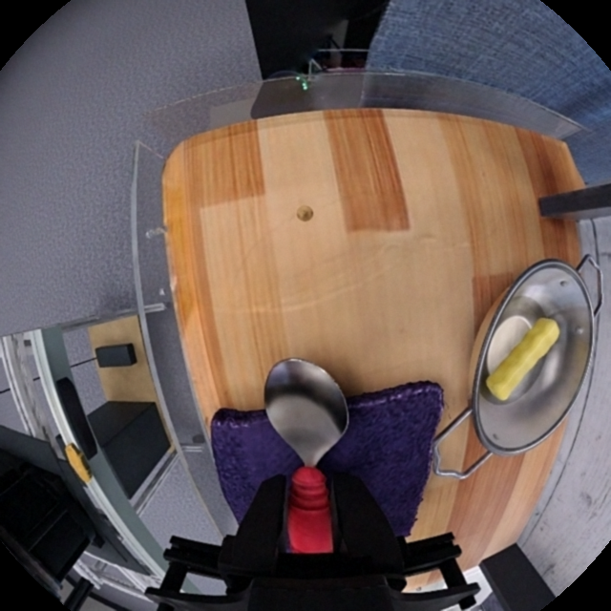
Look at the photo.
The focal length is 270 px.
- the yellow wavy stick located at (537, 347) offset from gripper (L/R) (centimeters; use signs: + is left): -12
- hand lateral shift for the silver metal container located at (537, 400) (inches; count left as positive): -5
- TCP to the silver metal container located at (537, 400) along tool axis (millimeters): 11
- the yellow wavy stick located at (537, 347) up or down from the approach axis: up
